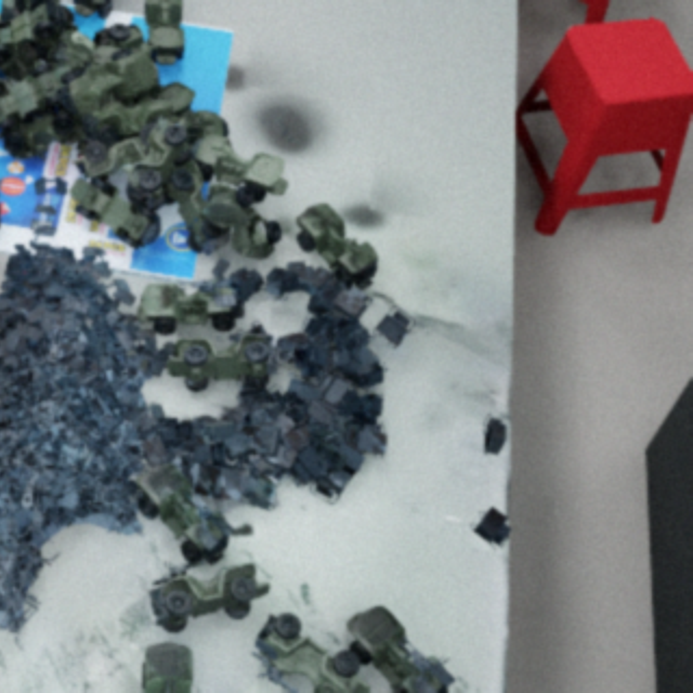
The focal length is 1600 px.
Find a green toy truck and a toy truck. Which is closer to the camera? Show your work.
Green toy truck: at (11, 111), depth ≈ 320.5 cm
Toy truck: at (200, 535), depth ≈ 271.1 cm
Compare the depths: 271.1 < 320.5
Answer: toy truck
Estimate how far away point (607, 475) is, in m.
3.787
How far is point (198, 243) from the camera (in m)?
3.132
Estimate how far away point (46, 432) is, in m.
2.768
